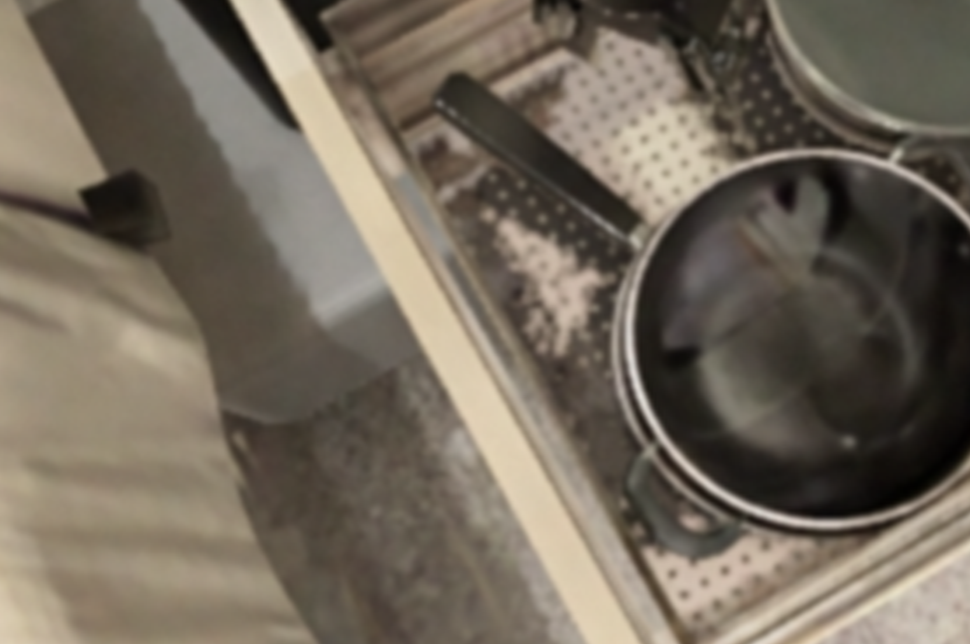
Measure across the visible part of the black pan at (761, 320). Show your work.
Actual size: about 22.5 cm
Edges: (787, 152), (835, 524)
Size in the image = sqrt((835 - 787)^2 + (524 - 152)^2) = 375 px
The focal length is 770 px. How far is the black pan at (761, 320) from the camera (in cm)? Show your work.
Depth = focal length * actual size / size in the image = 770 * 22.5 / 375 = 46.2 cm
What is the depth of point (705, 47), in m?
0.35
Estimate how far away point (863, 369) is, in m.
0.51
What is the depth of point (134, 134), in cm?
78.4
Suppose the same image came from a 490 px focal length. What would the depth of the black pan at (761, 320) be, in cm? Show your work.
Depth = focal length * actual size / size in the image = 490 * 22.5 / 375 = 29.4 cm
